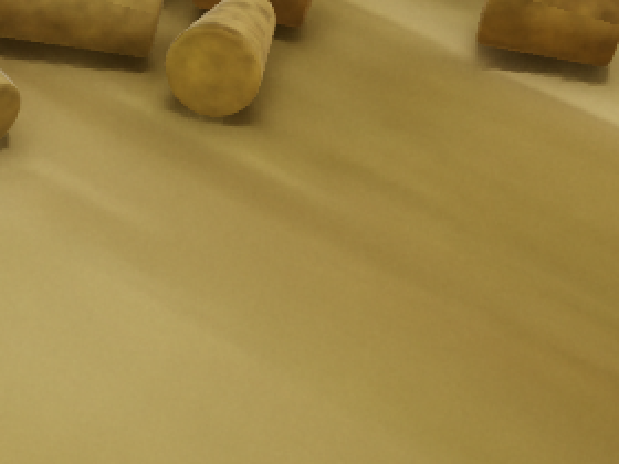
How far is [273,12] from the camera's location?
1.713 ft

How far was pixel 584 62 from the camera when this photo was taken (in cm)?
54.0

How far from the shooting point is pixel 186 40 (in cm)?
49.3

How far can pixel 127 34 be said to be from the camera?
50.8cm

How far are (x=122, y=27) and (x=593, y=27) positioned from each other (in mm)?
108

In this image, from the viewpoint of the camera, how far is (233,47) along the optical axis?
19.37 inches

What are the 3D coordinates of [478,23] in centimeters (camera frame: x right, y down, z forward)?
(4.0, -4.9, 54.7)

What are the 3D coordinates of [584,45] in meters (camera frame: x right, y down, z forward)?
(0.063, -0.043, 0.533)

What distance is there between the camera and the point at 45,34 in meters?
0.509

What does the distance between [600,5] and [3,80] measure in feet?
0.467

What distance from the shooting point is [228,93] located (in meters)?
0.497

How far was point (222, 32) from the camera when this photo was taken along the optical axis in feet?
1.612

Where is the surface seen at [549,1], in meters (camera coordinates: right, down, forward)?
(0.054, -0.052, 0.529)

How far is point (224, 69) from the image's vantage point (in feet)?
1.622
